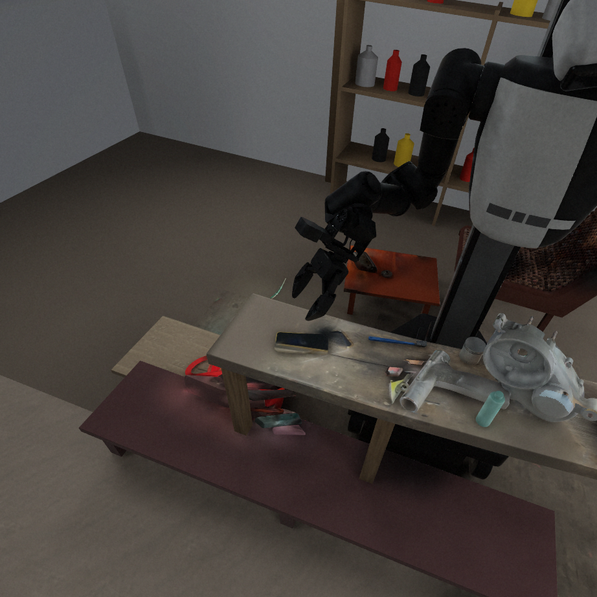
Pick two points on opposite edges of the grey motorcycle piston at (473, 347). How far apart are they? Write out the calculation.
Physical size ≈ 8.1 cm
Endpoints: (466, 363), (478, 338)
Size in the image = sqrt((478 - 466)^2 + (363 - 338)^2) = 28 px
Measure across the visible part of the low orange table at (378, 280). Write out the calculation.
Physical size ≈ 51.0 cm
Endpoints: (345, 281), (438, 280)
Size in the image = sqrt((438 - 345)^2 + (281 - 280)^2) = 93 px
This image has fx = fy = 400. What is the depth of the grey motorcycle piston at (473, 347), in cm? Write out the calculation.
Distance = focal length * physical size / size in the image = 400 * 8.1 / 28 = 115.7 cm
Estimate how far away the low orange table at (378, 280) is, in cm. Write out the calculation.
Distance = focal length * physical size / size in the image = 400 * 51.0 / 93 = 219.4 cm
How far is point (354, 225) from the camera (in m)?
0.873
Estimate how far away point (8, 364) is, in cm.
180.8
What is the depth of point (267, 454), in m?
1.397
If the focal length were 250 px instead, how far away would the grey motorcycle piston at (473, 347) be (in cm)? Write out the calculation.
Distance = focal length * physical size / size in the image = 250 * 8.1 / 28 = 72.3 cm
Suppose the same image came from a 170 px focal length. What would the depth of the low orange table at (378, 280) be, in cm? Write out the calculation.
Distance = focal length * physical size / size in the image = 170 * 51.0 / 93 = 93.2 cm
